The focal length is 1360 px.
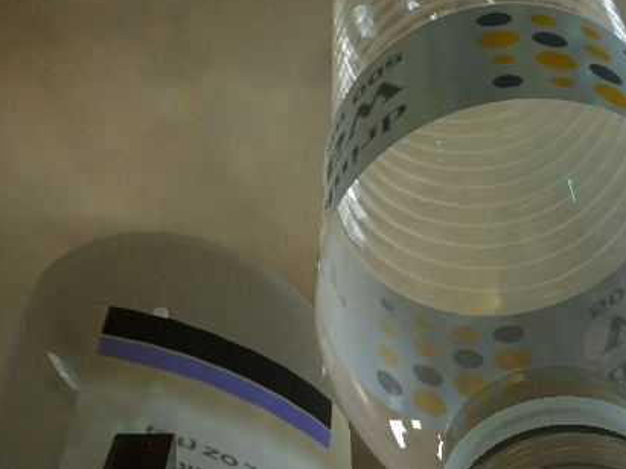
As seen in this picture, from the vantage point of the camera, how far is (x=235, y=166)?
0.349 metres

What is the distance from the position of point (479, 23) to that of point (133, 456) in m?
0.104

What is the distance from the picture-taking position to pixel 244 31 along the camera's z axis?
331mm

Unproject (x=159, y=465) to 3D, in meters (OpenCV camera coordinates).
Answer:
(-0.016, 0.025, 0.143)

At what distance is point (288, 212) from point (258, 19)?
5.4 cm

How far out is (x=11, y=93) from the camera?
33.8 cm

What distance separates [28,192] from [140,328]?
0.063 m

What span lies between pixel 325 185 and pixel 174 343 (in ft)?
0.318

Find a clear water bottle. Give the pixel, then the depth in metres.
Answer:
(494, 293), 0.169 metres

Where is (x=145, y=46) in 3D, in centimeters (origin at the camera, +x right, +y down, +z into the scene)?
(-4.1, -4.6, 33.2)

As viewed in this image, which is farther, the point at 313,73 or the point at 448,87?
the point at 313,73

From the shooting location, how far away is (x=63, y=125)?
0.343 m

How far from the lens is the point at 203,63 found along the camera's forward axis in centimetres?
33.5

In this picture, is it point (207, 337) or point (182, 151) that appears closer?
point (207, 337)

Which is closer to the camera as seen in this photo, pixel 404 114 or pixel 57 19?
pixel 404 114

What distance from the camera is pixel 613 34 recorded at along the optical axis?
0.743 ft

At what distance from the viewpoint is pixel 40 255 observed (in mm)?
362

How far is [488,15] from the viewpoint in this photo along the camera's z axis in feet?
0.724
